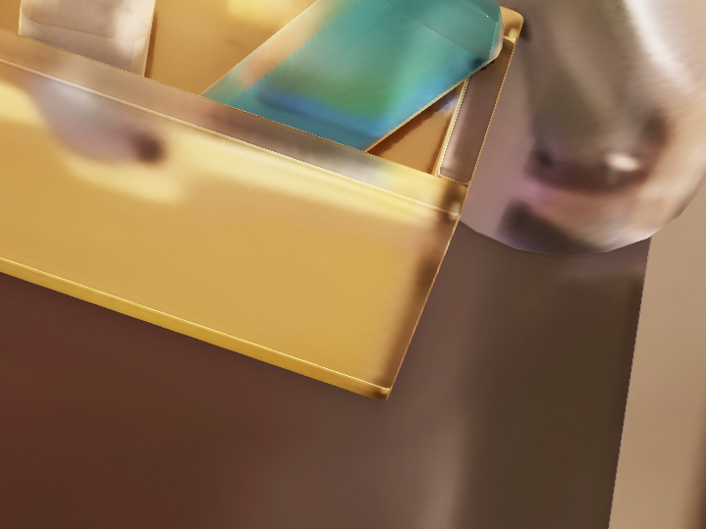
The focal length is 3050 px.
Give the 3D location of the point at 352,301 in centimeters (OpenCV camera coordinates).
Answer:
(0.0, 0.5, 44.6)

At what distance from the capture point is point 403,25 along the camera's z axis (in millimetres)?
415

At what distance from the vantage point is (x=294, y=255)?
17.30 inches

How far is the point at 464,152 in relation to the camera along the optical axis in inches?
16.55

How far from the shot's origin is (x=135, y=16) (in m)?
0.418

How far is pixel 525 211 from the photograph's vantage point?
0.473 metres

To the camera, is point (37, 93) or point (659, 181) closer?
point (37, 93)

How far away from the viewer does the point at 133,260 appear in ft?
1.494

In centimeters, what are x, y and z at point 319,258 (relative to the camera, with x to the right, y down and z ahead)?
(-0.5, -0.1, 43.8)

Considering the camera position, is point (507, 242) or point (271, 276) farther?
point (507, 242)

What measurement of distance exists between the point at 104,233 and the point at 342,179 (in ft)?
0.162

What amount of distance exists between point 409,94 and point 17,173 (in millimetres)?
60

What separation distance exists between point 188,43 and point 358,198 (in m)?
0.050

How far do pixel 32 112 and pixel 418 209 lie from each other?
5.6 centimetres

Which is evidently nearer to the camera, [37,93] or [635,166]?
[37,93]

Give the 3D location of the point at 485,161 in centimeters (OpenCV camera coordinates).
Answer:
(2.0, -1.6, 46.6)

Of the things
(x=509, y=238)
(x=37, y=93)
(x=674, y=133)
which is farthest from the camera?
(x=509, y=238)

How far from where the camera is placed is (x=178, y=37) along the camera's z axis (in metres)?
0.455

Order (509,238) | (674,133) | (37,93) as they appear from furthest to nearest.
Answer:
1. (509,238)
2. (674,133)
3. (37,93)

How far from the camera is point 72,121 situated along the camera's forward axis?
0.425 meters

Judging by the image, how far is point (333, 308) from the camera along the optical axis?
0.450m

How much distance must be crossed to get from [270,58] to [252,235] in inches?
1.02
